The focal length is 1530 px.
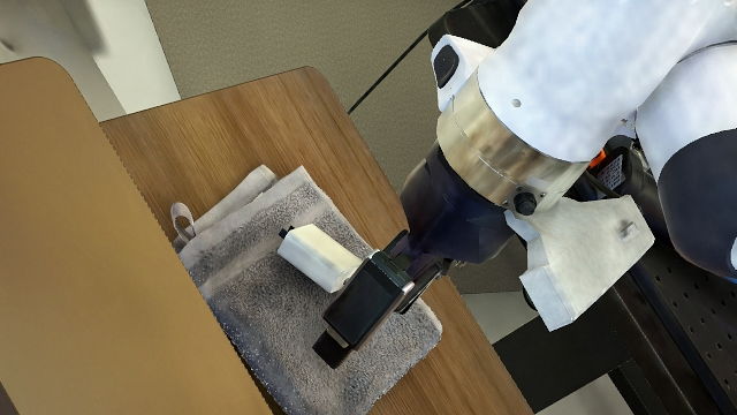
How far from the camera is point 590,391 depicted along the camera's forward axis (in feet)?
8.487

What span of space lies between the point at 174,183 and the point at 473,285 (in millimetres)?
1488

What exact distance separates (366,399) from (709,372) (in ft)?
1.172

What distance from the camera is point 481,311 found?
97.94 inches

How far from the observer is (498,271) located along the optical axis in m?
2.572

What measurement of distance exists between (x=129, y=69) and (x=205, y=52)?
0.169 m

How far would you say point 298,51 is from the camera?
8.194 feet

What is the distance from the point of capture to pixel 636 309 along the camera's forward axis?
4.085 feet

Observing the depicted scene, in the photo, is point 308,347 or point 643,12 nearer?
point 643,12

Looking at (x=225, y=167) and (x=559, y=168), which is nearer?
(x=559, y=168)

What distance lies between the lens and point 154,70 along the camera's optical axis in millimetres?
2231

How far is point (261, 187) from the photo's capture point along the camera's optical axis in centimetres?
110.9

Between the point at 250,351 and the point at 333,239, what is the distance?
14.4 cm

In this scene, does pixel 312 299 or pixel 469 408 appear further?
pixel 469 408

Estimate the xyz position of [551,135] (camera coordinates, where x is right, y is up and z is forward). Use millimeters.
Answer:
(103, 41, 865)

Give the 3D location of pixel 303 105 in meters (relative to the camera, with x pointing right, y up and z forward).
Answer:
(-0.051, 0.080, 1.202)

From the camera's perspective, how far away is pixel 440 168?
916 millimetres
